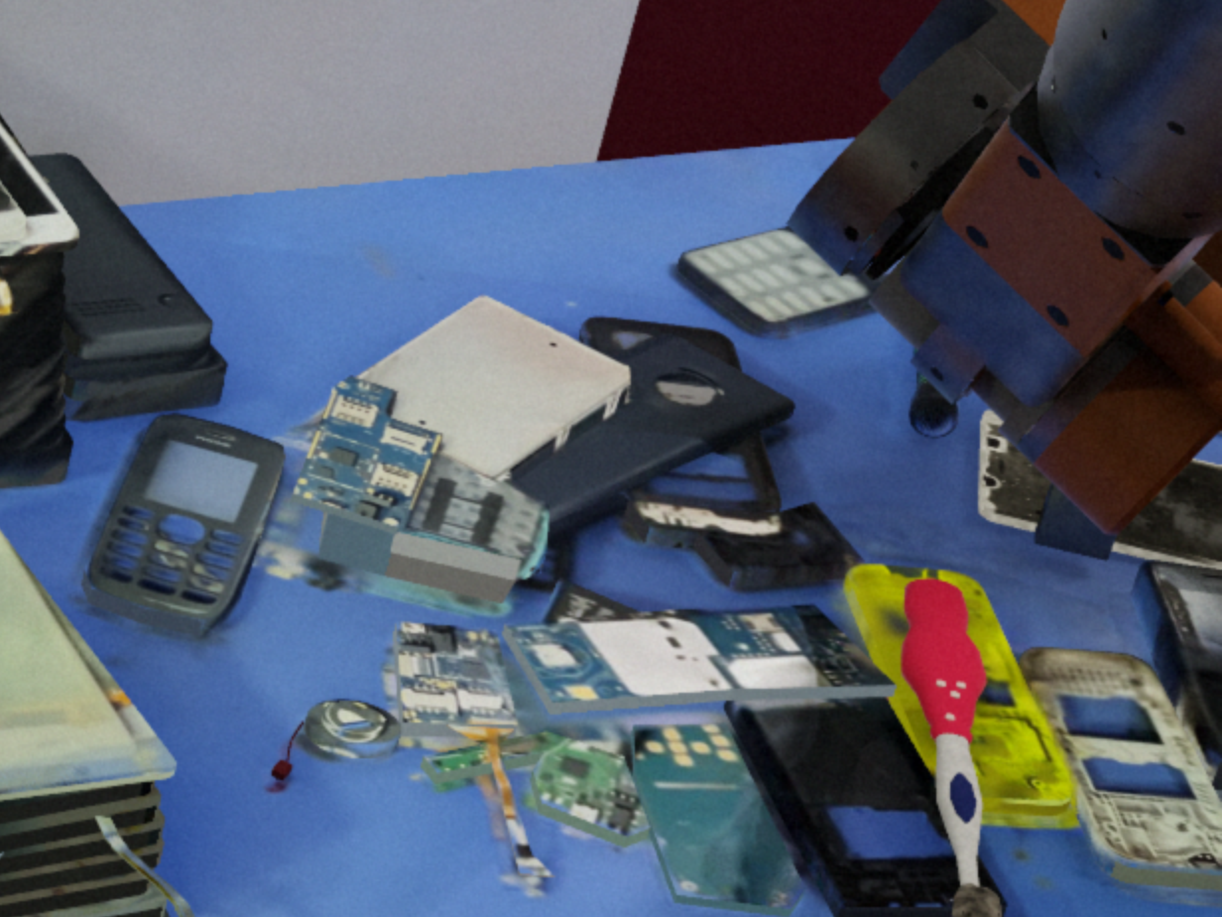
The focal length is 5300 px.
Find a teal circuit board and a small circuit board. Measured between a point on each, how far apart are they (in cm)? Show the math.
Teal circuit board: pixel (673, 767), depth ≈ 149.7 cm
Small circuit board: pixel (435, 687), depth ≈ 150.0 cm
Offset in the image plane ≈ 7.1 cm
Depth offset = 150.0 - 149.7 = 0.3 cm
Total distance = √(offset in the image plane² + depth offset²) = √(7.1² + 0.3²) = 7.1 cm
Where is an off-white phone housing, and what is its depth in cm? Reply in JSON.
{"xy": [1123, 711], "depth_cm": 156.4}
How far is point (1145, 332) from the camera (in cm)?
125.9
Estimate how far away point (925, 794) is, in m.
1.506
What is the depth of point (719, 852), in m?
1.468
